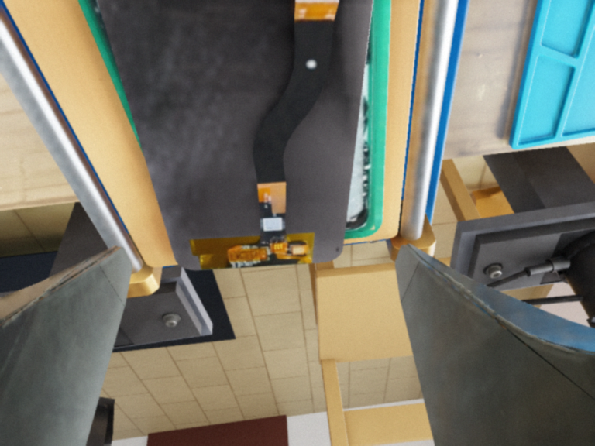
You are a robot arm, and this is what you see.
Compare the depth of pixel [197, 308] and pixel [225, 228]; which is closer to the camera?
Pixel [225, 228].
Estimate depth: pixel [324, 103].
Roughly 5.8 in.
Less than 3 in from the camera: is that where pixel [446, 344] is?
No.
